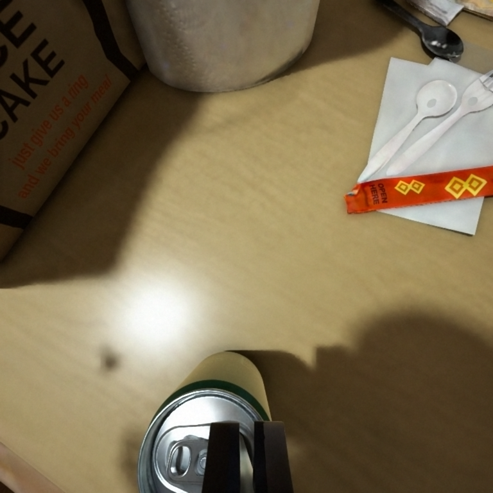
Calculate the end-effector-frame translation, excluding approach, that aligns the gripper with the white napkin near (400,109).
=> Right: 14.6cm / up: 14.5cm.
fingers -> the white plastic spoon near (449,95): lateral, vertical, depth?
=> Right: 19.2cm / up: 15.8cm / forward: 22.4cm.
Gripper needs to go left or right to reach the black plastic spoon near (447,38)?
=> Right.
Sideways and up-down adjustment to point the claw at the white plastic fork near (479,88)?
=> Right: 22.3cm / up: 16.5cm.
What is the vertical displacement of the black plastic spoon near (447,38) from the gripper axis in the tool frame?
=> Up: 22.0cm.
